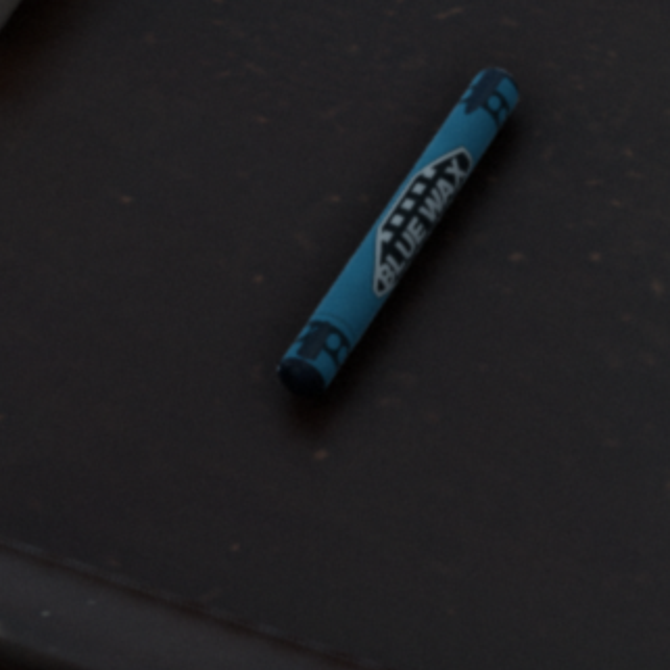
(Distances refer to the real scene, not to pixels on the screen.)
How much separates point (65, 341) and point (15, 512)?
0.036m

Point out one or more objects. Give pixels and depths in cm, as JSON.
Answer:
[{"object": "crayon", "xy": [460, 128], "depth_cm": 53.8}]

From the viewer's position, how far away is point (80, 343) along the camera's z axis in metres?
0.521

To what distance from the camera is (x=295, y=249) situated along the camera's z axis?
533 millimetres

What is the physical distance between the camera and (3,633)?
447 millimetres

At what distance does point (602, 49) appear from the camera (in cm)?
56.3

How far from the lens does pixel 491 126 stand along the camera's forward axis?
542mm

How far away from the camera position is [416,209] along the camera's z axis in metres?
0.527

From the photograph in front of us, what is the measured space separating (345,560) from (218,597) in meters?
0.020

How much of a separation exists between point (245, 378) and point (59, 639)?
79mm

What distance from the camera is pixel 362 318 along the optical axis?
51.3 centimetres

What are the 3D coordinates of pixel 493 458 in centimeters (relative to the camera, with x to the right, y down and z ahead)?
(2.5, 1.9, 50.2)

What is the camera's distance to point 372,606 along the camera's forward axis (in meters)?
0.483

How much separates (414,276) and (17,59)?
8.7cm

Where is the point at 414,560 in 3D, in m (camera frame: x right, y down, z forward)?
(0.012, 0.034, 0.489)
